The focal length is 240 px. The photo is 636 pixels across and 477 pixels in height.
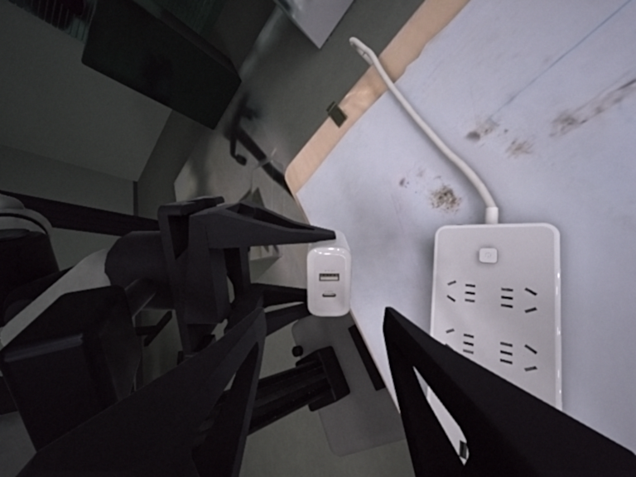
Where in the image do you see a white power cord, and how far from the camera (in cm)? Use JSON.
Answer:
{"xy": [366, 52], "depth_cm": 36.1}

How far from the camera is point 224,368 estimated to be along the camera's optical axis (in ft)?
0.225

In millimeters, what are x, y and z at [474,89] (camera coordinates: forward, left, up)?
(262, -168, 161)

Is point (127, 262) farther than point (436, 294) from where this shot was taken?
No

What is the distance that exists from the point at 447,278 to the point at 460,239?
37mm

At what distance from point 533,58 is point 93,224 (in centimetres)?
148.2

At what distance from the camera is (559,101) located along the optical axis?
215mm

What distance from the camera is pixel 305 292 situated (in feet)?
0.630

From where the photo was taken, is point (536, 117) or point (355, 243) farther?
point (355, 243)

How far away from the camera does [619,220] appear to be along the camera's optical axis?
182 millimetres

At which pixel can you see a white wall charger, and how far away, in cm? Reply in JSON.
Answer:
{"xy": [335, 264], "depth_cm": 14.8}

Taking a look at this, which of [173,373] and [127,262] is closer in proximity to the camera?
[173,373]

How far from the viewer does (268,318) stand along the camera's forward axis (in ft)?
0.529

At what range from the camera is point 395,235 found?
0.958 ft

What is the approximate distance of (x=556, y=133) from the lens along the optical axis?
8.36 inches

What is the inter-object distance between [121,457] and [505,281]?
9.44 inches

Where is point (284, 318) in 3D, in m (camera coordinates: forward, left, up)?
(0.165, 0.023, -0.054)

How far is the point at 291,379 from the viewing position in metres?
0.691

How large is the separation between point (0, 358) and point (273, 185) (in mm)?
1448
